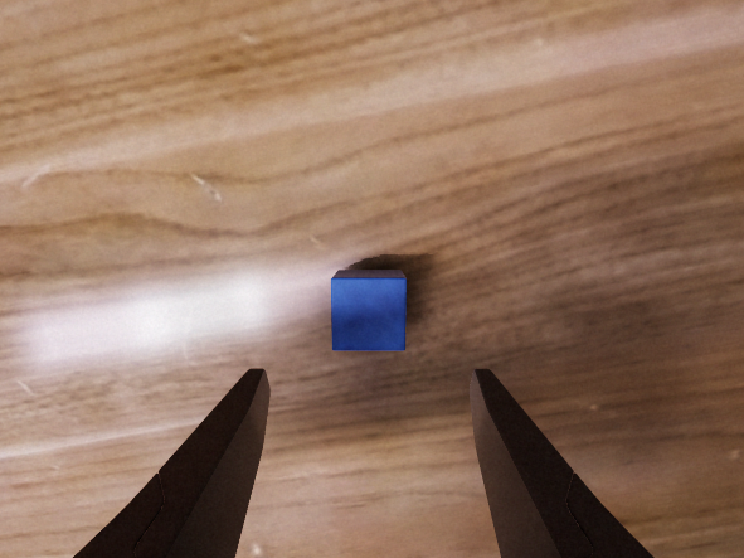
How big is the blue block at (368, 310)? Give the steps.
True size ≈ 3.0 cm
Edges: (368, 269), (368, 351)
Size in pixels = 351 - 269 = 82 px
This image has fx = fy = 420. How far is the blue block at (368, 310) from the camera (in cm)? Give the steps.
Depth = focal length × true size / size in pixels = 420 × 3.0 / 82 = 15.4 cm
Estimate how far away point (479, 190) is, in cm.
15.7
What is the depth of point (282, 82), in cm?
15.0
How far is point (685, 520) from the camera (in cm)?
18.3
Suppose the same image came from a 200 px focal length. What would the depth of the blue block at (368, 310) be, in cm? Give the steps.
Depth = focal length × true size / size in pixels = 200 × 3.0 / 82 = 7.3 cm
